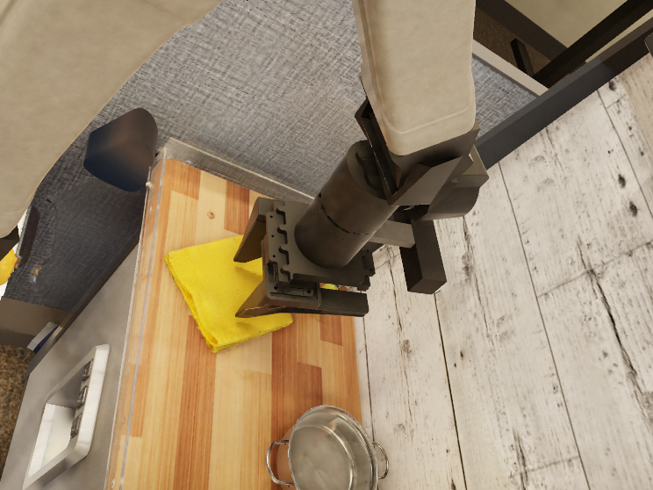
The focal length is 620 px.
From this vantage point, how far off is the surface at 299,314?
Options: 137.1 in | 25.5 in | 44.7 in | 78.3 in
25.5 in
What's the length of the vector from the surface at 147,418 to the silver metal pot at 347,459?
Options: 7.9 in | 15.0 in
7.9 in
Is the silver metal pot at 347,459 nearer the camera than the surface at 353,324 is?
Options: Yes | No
Yes
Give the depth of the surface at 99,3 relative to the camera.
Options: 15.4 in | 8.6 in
8.6 in
